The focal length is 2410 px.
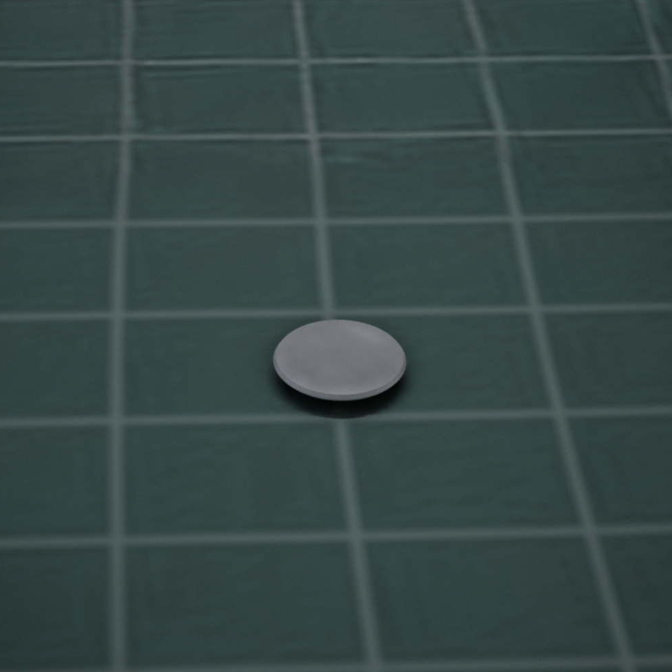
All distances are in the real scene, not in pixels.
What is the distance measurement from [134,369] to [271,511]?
0.185ft

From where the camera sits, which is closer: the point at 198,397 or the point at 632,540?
the point at 632,540

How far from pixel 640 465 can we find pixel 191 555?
0.318ft

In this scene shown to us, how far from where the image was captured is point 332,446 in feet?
1.65

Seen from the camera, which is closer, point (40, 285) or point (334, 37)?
point (40, 285)

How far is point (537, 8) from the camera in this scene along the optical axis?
0.66 metres

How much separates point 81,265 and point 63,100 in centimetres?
7.7

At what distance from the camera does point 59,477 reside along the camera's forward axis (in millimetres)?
491

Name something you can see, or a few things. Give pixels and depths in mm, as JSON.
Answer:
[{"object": "small round disc", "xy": [315, 365], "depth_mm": 514}]

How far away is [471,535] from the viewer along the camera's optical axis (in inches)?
18.88

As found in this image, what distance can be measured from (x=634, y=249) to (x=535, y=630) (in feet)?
0.45

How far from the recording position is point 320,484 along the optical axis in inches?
19.35

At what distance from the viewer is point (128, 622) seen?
456mm

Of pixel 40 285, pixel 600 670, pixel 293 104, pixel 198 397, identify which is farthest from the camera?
pixel 293 104

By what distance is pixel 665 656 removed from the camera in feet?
1.48

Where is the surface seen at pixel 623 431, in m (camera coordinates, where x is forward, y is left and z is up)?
(0.508, -0.061, -0.020)

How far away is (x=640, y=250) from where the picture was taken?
566 millimetres

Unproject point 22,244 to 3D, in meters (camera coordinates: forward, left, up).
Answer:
(0.561, 0.073, 0.021)
